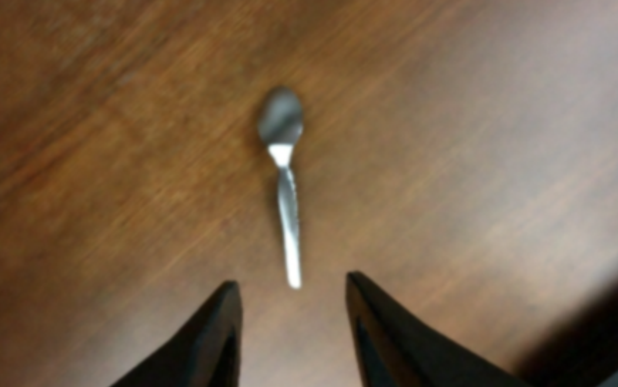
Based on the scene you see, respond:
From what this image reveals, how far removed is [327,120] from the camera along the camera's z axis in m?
0.195

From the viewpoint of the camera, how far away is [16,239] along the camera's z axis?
0.597 ft

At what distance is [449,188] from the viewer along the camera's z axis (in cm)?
20.7

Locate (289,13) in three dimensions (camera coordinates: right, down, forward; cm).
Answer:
(-1.4, -11.2, 18.5)

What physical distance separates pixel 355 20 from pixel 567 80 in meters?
0.138

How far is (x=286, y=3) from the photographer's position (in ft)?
0.606

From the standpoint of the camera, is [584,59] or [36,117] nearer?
[36,117]

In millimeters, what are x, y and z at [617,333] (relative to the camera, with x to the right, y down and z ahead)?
(199, 92, 221)

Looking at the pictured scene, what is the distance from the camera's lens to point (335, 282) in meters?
0.207

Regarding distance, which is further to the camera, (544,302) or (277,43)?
(544,302)

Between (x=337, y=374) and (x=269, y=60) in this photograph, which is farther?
(x=337, y=374)

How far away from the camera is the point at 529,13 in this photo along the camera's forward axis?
20.0 centimetres

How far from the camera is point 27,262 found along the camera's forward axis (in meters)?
0.184

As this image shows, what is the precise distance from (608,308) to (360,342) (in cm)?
23.7

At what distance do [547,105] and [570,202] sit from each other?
65 mm

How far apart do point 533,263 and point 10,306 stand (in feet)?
1.175

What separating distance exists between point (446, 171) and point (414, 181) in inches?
0.86

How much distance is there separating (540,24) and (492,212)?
4.69 inches

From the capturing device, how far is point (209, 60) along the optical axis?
183 millimetres

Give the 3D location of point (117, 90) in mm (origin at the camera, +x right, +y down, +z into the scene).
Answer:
(-124, -66, 179)

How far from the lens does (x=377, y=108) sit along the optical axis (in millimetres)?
197
